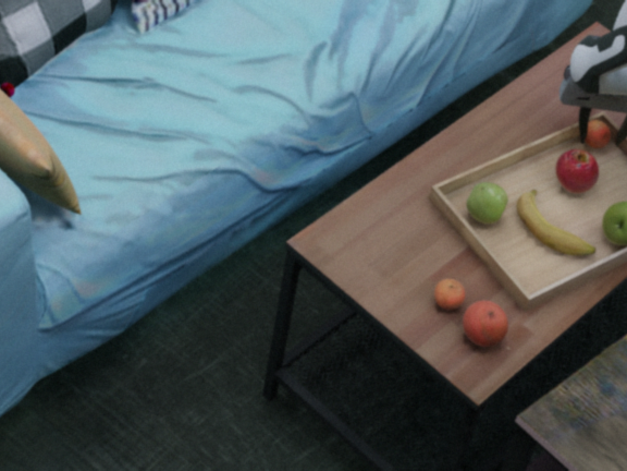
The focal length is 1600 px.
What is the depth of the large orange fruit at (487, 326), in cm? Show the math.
True size ≈ 7.7 cm
Opposite edges: (469, 307), (501, 340)
Apparent size = √((501 - 469)² + (340 - 307)²) = 46 px
Distance from the camera = focal length × true size / apparent size = 1600 × 7.7 / 46 = 267.8 cm
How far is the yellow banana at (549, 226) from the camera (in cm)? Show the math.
True size ≈ 15.2 cm
Opposite edges: (519, 197), (578, 255)
Apparent size = √((578 - 519)² + (255 - 197)²) = 83 px
Distance from the camera = focal length × true size / apparent size = 1600 × 15.2 / 83 = 293.0 cm
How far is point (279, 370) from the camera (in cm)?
308.0
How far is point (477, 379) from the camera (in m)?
2.660
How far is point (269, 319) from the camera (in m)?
3.277
